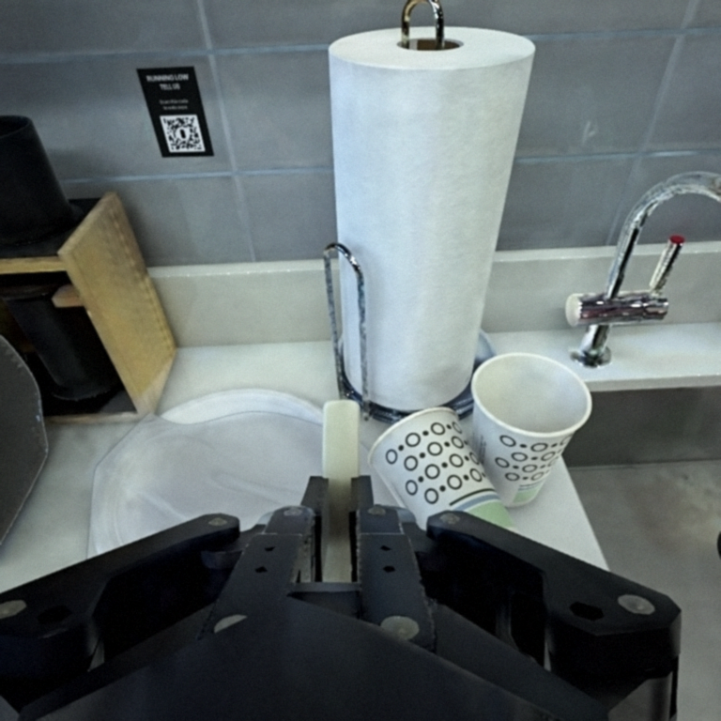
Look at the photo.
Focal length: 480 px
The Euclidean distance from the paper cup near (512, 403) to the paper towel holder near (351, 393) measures 15.9 cm.
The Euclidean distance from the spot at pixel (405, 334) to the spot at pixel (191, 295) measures 28.0 cm.
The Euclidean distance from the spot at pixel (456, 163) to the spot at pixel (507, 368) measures 18.0 cm.
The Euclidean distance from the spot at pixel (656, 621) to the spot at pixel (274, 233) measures 50.3 cm.
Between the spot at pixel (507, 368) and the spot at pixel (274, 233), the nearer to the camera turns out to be the spot at pixel (507, 368).
